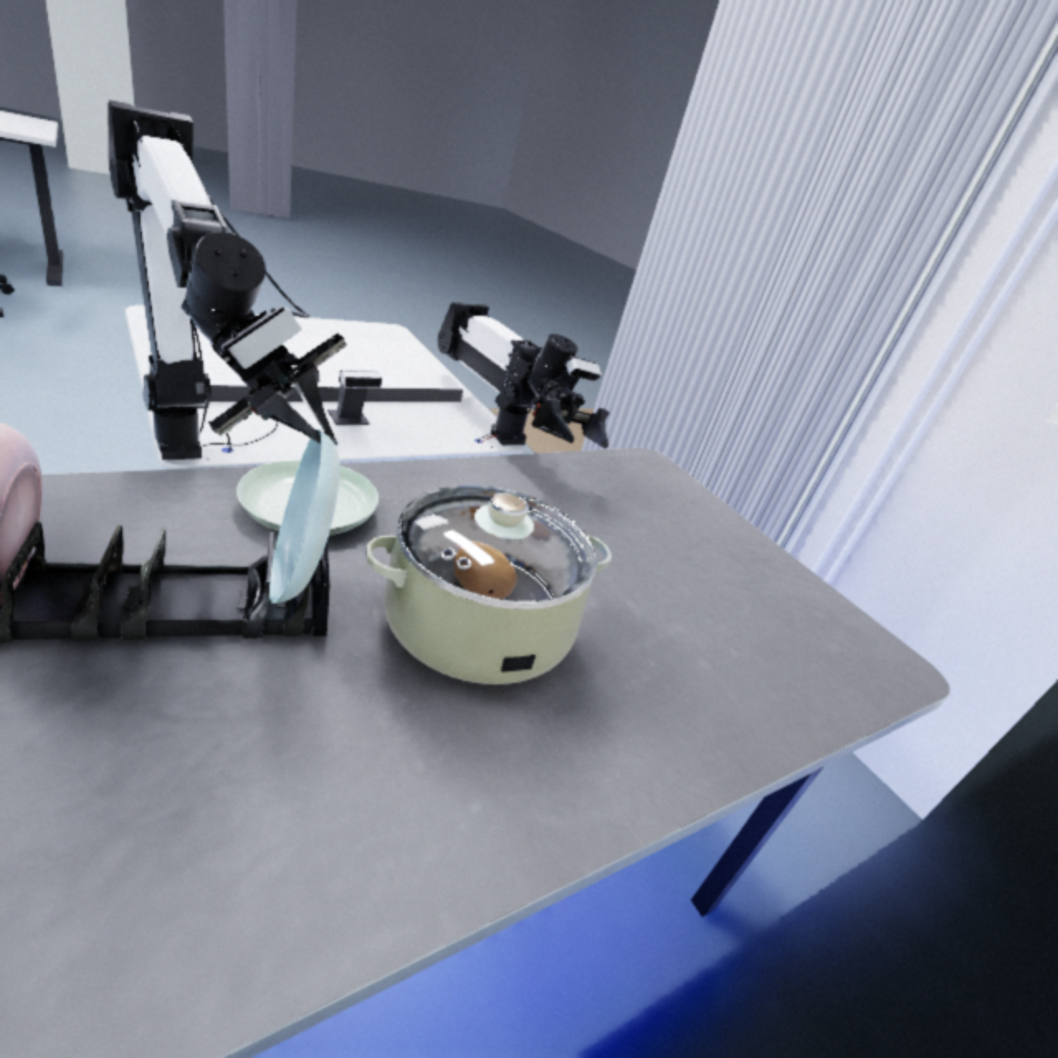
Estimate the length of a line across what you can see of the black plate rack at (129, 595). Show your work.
Physical span: about 12.8 cm
Edge pixels: (163, 527), (165, 636)
Apparent span = sqrt((165 - 163)^2 + (636 - 527)^2) = 109 px
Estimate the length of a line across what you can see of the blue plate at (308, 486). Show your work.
Physical span: about 17.4 cm
Edge pixels: (287, 599), (328, 436)
Apparent span = sqrt((328 - 287)^2 + (599 - 436)^2) = 168 px
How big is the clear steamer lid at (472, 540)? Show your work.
Physical span: about 23.4 cm
Edge pixels: (398, 525), (596, 565)
Apparent span = sqrt((596 - 398)^2 + (565 - 525)^2) = 202 px
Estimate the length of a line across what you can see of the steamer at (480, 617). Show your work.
Physical span: about 23.1 cm
Edge pixels: (383, 593), (575, 641)
Apparent span = sqrt((575 - 383)^2 + (641 - 593)^2) = 198 px
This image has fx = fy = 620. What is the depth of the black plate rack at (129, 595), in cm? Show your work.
Depth = focal length * physical span / apparent span = 620 * 12.8 / 109 = 72.8 cm
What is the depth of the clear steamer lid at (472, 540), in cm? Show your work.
Depth = focal length * physical span / apparent span = 620 * 23.4 / 202 = 71.8 cm
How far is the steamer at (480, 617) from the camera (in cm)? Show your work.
Depth = focal length * physical span / apparent span = 620 * 23.1 / 198 = 72.3 cm
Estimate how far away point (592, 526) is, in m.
1.093
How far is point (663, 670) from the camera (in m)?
0.820
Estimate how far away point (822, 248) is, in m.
1.764
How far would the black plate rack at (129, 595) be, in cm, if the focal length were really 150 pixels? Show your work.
Depth = focal length * physical span / apparent span = 150 * 12.8 / 109 = 17.6 cm
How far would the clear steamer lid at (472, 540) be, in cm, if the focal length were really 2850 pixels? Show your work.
Depth = focal length * physical span / apparent span = 2850 * 23.4 / 202 = 330.1 cm
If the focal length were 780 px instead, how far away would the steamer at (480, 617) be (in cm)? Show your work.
Depth = focal length * physical span / apparent span = 780 * 23.1 / 198 = 91.0 cm
